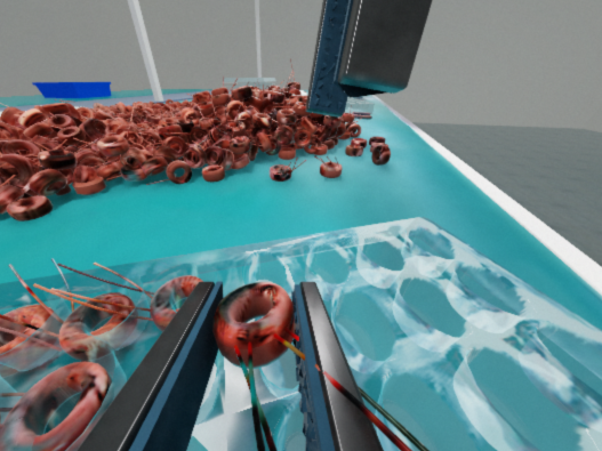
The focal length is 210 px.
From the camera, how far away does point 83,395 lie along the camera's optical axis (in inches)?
2.47

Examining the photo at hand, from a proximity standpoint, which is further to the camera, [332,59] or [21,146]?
[21,146]

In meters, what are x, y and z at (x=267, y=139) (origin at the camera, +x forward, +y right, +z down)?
(0.276, -0.050, -0.117)

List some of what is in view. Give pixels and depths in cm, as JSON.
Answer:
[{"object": "copper coil", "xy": [265, 340], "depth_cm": 5.9}]

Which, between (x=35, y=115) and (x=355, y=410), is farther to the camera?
(x=35, y=115)

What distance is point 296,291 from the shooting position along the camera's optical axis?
0.244ft

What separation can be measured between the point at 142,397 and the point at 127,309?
71mm

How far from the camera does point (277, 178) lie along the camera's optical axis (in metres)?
0.240

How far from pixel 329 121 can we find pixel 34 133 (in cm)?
38.0

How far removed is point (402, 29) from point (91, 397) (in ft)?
0.472

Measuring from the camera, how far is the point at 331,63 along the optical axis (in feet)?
0.326

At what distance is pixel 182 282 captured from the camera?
10.1 cm

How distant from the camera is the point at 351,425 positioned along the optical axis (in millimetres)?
38

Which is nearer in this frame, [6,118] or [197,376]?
[197,376]

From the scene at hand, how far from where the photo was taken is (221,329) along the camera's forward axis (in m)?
0.060

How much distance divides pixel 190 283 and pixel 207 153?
195 mm

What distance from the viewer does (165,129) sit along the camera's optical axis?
0.216 meters

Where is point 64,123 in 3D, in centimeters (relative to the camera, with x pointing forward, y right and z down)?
(22.9, -31.3, -13.3)
